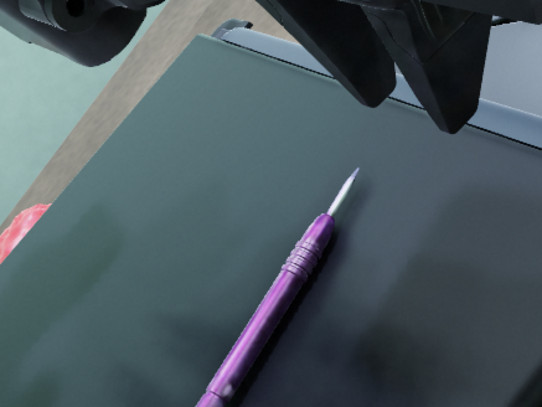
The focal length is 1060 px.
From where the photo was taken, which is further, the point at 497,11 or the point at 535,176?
the point at 535,176

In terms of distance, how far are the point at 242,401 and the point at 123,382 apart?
0.079 m

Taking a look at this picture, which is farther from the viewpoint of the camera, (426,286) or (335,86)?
(335,86)

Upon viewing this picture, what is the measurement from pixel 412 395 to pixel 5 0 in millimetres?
170

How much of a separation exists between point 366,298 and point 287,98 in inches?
5.99

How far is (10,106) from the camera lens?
1.607 meters

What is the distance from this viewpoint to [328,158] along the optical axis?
414mm

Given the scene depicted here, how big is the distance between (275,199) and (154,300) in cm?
6.8

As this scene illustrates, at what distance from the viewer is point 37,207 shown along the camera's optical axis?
1.063 meters

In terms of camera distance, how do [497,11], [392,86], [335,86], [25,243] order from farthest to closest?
[25,243], [335,86], [392,86], [497,11]

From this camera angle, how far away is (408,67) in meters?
0.251

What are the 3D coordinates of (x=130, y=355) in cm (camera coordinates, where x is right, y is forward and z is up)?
(-5.6, 42.6, -6.1)

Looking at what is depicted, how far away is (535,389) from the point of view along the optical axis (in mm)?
274

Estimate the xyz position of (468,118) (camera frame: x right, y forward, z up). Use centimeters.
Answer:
(5.1, 27.4, 2.2)

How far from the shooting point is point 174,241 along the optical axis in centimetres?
46.2

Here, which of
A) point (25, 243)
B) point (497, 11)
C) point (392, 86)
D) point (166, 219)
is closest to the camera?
point (497, 11)

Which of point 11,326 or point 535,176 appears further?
point 11,326

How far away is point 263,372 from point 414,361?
0.215ft

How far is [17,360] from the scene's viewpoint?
1.632ft

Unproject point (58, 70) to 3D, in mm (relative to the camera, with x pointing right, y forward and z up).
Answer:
(-333, 1646, 209)

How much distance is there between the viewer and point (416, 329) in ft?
1.040

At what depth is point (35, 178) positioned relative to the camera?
5.368ft

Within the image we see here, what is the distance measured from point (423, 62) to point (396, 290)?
0.108 meters
